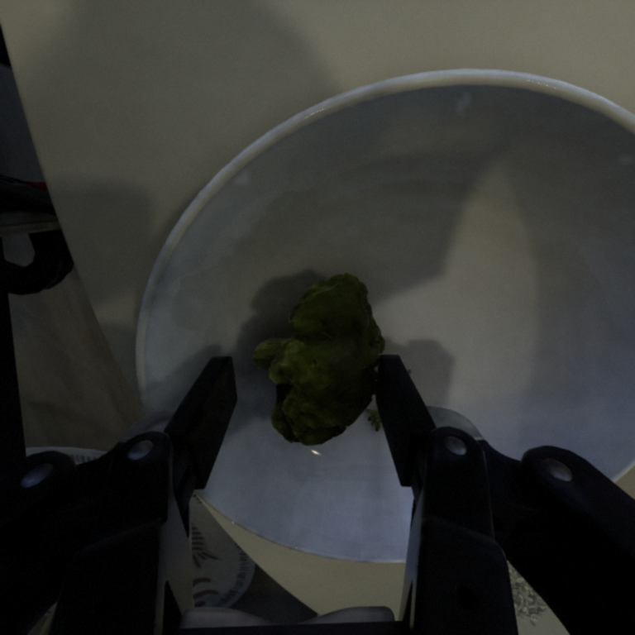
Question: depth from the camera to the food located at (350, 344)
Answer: 94 mm.

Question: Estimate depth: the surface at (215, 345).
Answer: 119 mm.

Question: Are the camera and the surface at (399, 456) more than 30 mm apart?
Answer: Yes.

